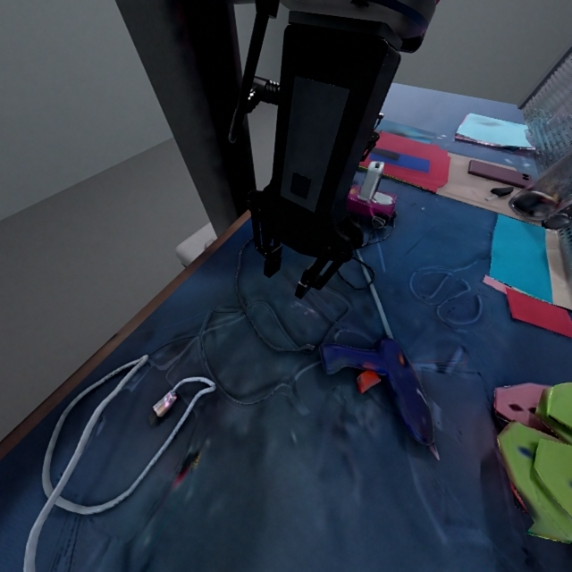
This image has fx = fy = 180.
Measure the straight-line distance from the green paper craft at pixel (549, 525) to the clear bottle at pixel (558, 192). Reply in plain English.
Straight-line distance, the green paper craft at pixel (549, 525) to the clear bottle at pixel (558, 192): 529 mm.

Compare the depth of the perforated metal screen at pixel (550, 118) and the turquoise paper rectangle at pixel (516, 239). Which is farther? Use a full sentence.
For the perforated metal screen at pixel (550, 118) versus the turquoise paper rectangle at pixel (516, 239), the deeper object is the perforated metal screen.

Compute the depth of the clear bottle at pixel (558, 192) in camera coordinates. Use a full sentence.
Seen from the camera, the clear bottle at pixel (558, 192) lies at a depth of 341 mm.

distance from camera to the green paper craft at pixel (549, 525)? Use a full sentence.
The camera depth at the green paper craft at pixel (549, 525) is 140 mm.

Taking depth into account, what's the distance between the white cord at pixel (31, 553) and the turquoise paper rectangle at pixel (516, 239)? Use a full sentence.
The turquoise paper rectangle at pixel (516, 239) lies at a distance from the white cord at pixel (31, 553) of about 732 mm.

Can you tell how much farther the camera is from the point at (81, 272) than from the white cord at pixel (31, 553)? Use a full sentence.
The point at (81, 272) is more remote from the camera than the white cord at pixel (31, 553) by 1049 mm.

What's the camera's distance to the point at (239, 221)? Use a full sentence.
Along the camera's viewing axis, the point at (239, 221) is 372 mm out.

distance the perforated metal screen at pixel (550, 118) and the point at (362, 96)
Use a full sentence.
The real-world distance between the perforated metal screen at pixel (550, 118) and the point at (362, 96) is approximately 1048 mm.

